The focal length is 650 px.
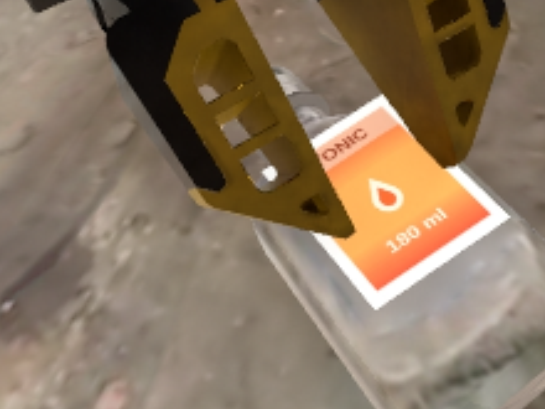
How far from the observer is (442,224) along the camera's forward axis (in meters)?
0.157

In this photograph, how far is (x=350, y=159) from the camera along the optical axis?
17.4 cm

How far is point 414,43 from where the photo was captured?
144 mm

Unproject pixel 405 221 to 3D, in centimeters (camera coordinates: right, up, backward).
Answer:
(3.4, -0.4, -16.0)

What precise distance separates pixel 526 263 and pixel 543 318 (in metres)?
0.014

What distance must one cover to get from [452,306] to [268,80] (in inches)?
2.59

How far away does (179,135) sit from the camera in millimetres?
130

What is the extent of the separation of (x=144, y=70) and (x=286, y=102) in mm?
29

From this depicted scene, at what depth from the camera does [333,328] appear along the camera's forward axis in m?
0.155

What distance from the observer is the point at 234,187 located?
13.7 centimetres

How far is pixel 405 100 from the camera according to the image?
165 millimetres

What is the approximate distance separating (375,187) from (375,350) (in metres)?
0.042

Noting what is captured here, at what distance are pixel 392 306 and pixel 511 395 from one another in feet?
0.104

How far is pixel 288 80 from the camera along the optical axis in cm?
20.3

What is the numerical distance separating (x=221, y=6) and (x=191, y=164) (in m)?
0.032

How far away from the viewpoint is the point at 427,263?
0.500 feet

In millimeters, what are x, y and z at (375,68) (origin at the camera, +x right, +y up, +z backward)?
(29, 37, -172)

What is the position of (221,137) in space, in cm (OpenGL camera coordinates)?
(-0.9, 1.4, -13.3)
